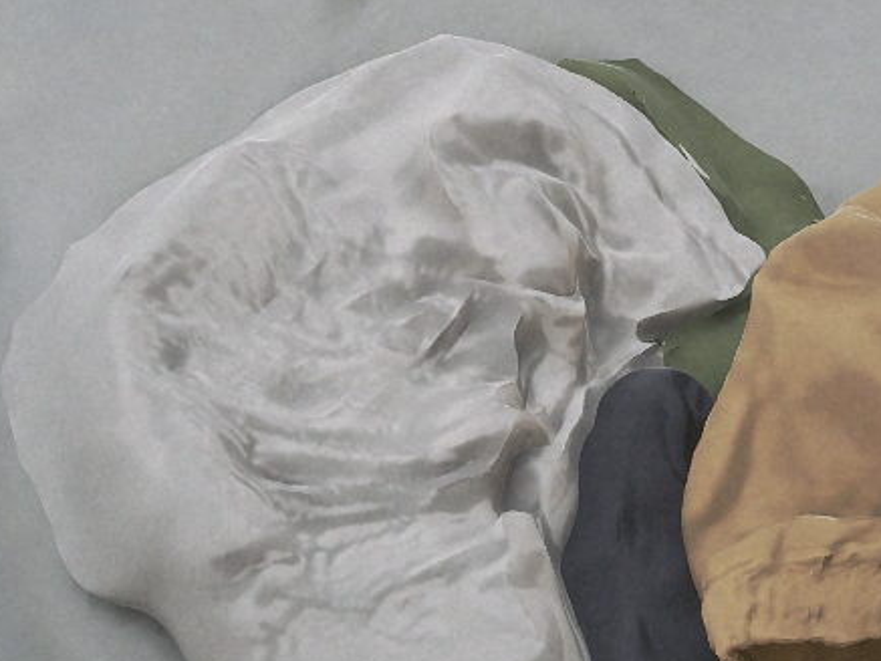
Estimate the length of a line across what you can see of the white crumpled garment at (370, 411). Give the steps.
Actual size: about 22.4 cm
Edge pixels: (29, 306), (578, 476)
Size in the image = sqrt((578 - 29)^2 + (476 - 306)^2) = 575 px
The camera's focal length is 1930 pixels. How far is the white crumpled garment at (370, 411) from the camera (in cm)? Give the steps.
Depth = focal length * actual size / size in the image = 1930 * 22.4 / 575 = 75.2 cm
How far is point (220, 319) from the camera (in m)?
0.73
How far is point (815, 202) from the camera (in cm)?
82.2
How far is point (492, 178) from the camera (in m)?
0.74
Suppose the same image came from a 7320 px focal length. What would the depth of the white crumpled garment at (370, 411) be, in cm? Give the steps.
Depth = focal length * actual size / size in the image = 7320 * 22.4 / 575 = 285.2 cm
